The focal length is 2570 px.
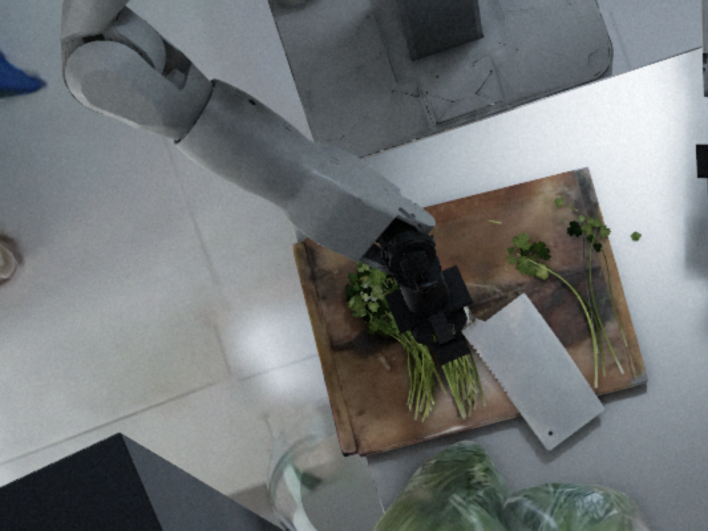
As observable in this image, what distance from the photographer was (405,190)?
3525 mm

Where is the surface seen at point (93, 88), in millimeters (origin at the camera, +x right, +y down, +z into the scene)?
(-311, -212, 3065)

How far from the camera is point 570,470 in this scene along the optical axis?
3439 mm

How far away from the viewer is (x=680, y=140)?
350.5 cm

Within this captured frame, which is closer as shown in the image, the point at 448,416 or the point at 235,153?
the point at 235,153

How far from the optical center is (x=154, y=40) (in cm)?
309.2

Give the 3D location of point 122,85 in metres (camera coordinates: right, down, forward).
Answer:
(-0.275, -0.214, 3.057)

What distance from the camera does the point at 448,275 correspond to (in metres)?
3.329

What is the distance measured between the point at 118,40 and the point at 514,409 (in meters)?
0.774

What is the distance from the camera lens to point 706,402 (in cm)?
343.9

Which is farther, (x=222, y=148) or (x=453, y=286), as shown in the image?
(x=453, y=286)

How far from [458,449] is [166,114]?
25.54 inches

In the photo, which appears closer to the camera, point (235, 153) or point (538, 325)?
point (235, 153)

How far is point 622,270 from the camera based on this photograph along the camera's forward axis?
3.480m

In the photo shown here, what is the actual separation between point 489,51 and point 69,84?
116.5 cm

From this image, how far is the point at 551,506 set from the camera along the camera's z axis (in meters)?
3.321

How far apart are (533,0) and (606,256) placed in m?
0.773

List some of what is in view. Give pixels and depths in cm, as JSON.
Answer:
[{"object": "cleaver knife", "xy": [549, 390], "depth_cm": 343.0}, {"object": "wooden cutting board", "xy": [490, 282], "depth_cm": 346.6}]
